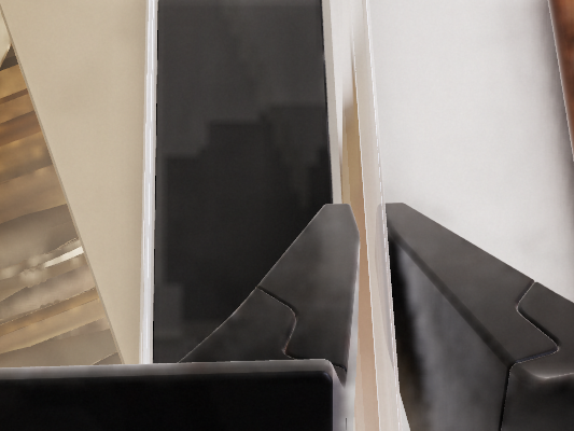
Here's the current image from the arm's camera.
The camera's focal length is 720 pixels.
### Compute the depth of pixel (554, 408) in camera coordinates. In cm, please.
Roughly 5 cm.

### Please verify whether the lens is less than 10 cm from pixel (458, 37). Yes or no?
No.

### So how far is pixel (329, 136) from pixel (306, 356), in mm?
Roughly 107 mm.

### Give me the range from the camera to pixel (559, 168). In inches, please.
Roughly 7 in.

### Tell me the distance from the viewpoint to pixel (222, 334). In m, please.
Roughly 0.07 m.

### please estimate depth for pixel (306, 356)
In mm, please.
Roughly 62 mm.

